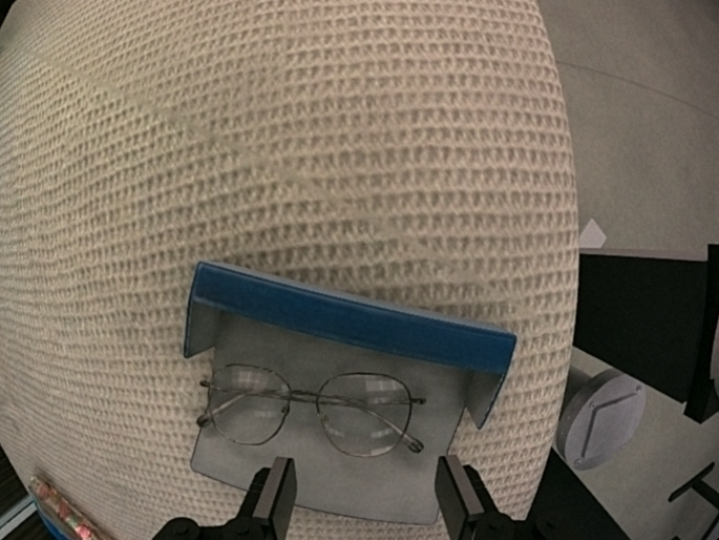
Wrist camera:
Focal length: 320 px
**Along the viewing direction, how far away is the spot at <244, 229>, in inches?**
6.7

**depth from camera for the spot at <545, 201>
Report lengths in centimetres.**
16.2

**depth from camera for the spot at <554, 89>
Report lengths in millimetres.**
156

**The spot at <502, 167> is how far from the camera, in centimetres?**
16.2

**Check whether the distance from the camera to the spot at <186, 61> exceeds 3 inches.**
yes

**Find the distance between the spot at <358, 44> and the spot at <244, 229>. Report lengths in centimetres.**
13.2

